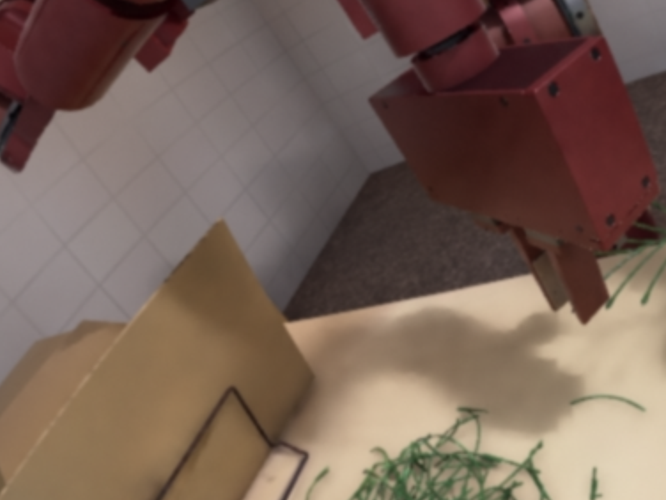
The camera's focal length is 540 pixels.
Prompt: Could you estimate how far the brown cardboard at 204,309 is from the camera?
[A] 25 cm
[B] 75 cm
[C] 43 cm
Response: C

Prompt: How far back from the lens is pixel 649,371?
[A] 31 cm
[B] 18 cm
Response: A

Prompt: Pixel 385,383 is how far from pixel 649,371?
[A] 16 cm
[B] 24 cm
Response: B

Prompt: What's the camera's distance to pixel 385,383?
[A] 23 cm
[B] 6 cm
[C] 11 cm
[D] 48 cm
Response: D

